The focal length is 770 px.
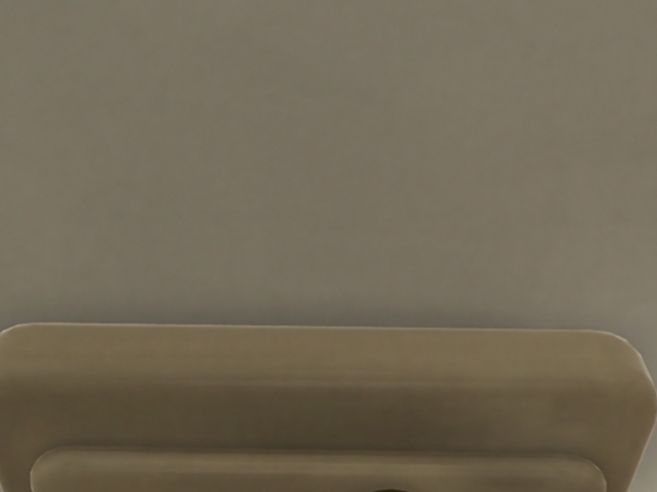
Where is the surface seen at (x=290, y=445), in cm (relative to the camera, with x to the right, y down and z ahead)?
(-0.3, 1.6, 6.0)

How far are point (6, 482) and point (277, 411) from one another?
0.025 metres

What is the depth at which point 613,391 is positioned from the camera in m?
0.056

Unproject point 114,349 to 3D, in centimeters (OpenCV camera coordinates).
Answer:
(-1.6, 0.8, 5.8)

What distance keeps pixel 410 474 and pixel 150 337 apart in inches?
0.90

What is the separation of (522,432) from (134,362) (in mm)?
30

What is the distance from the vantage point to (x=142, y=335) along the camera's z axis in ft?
0.194

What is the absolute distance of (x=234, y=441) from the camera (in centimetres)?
6.0

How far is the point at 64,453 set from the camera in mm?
60

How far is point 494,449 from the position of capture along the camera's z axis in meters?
0.060

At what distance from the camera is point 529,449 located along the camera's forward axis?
6.0cm

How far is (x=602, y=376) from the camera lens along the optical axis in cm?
5.6

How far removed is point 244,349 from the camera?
2.28 inches

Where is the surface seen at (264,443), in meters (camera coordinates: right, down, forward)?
(-0.005, 0.016, 0.060)

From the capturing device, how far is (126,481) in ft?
0.196
